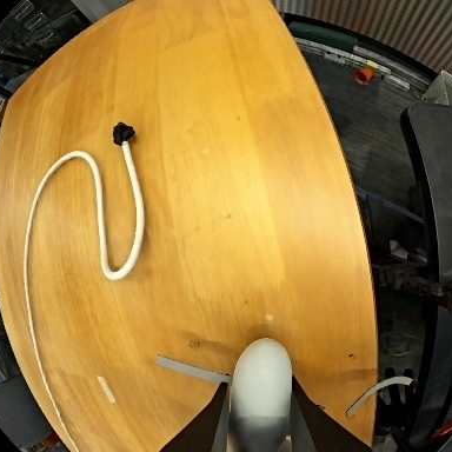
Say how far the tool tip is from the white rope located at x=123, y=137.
216 mm
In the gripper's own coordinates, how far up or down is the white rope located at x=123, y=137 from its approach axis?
177 mm up
